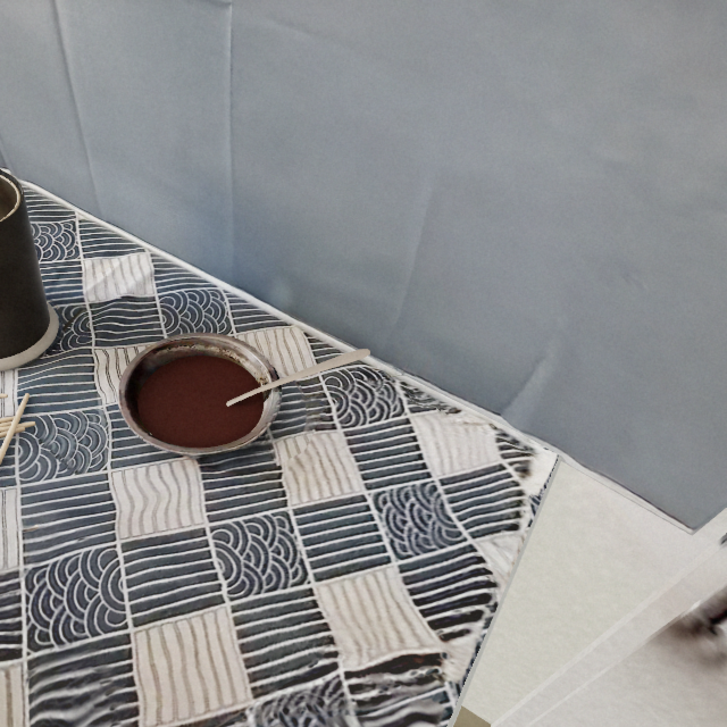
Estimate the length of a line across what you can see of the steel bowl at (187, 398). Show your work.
Physical size ≈ 15.4 cm
Edges: (117, 394), (281, 394)
Size in pixels = 281 − 117 = 164 px
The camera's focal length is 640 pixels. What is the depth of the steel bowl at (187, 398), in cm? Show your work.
Depth = focal length × physical size ÷ size in pixels = 640 × 15.4 ÷ 164 = 60.1 cm
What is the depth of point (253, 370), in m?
0.672
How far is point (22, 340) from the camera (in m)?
0.647
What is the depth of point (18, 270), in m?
0.599
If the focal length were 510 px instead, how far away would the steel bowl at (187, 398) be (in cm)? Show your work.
Depth = focal length × physical size ÷ size in pixels = 510 × 15.4 ÷ 164 = 47.9 cm
